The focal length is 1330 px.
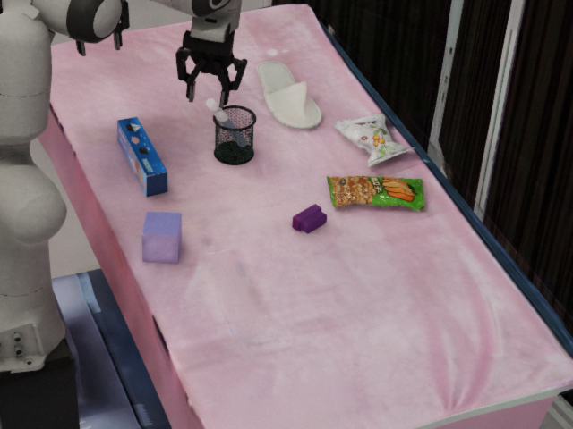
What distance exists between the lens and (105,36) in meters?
2.03

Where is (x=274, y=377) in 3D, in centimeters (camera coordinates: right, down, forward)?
(-2.1, 28.5, 233.0)

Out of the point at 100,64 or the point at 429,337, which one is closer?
the point at 429,337

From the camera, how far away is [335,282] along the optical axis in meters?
2.53

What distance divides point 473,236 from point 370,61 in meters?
1.07

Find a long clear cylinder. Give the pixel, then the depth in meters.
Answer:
(219,113), 2.707 meters

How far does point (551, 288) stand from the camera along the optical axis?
3.08 metres

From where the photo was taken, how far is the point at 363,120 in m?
2.93

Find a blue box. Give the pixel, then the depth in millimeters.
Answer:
(141, 149), 2751 millimeters

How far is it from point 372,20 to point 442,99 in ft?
1.07

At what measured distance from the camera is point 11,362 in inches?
90.36

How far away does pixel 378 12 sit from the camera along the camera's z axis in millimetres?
3503

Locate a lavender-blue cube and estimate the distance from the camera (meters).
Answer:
(158, 231), 2.519 meters

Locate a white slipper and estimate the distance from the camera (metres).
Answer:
[300,113], 2.936 metres

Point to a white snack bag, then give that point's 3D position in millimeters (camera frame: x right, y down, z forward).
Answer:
[363,133], at (164, -174, 2856)

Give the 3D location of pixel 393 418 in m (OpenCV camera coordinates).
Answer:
(0.182, 0.347, 2.265)

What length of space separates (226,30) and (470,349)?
0.73 metres

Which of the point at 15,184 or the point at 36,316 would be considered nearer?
the point at 15,184

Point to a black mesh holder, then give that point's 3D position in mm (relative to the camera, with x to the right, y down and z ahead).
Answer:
(224, 152), at (-132, -132, 2841)

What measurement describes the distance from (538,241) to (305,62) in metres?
0.69

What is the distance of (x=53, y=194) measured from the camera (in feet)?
6.82

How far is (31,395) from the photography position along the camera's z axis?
7.748ft

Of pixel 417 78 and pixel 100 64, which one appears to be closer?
pixel 100 64
